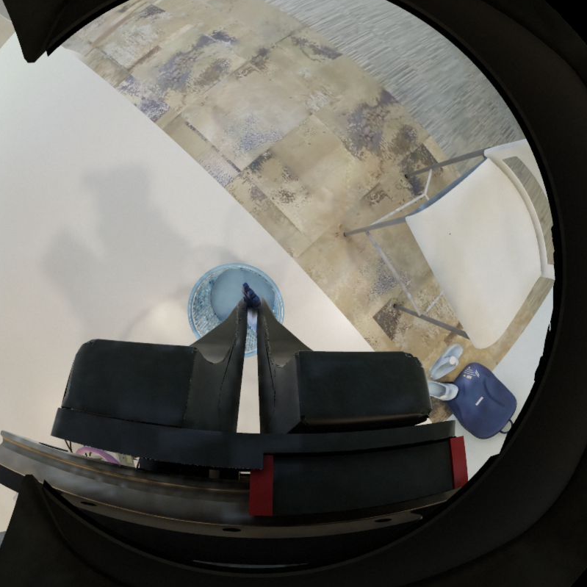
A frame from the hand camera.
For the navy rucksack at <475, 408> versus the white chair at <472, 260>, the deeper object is the navy rucksack.
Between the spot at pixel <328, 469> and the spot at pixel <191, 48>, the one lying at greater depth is the spot at pixel <191, 48>.
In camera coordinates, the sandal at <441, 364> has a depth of 1.51 m.
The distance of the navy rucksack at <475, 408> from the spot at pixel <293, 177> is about 1.66 m.
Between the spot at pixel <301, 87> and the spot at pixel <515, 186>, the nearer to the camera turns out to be the spot at pixel <515, 186>.
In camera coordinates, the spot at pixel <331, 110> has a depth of 1.32 m.
